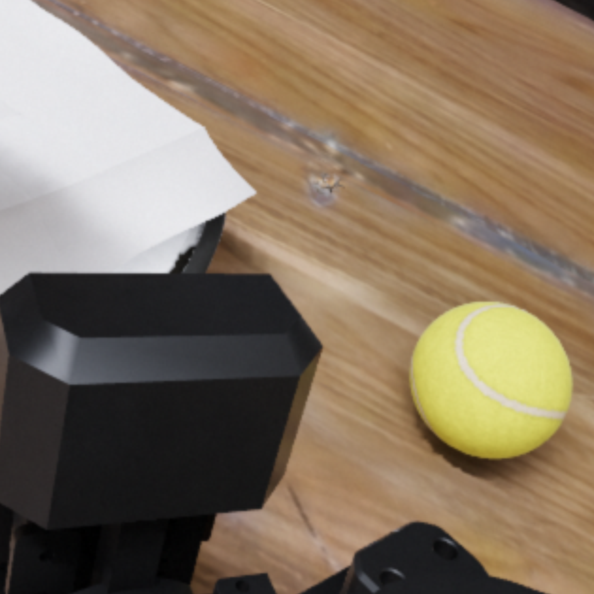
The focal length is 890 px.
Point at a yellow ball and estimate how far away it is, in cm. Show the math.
Position in the image: (481, 383)
Opposite edges: (435, 435), (544, 326)
Size in pixels = √((544 - 435)² + (435 - 326)²) = 154 px
Physical size ≈ 6.2 cm
Distance from the camera = focal length × physical size / size in pixels = 890 × 6.2 / 154 = 35.8 cm
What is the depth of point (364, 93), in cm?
51.5
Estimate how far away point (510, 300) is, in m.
0.451
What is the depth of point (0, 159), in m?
0.285
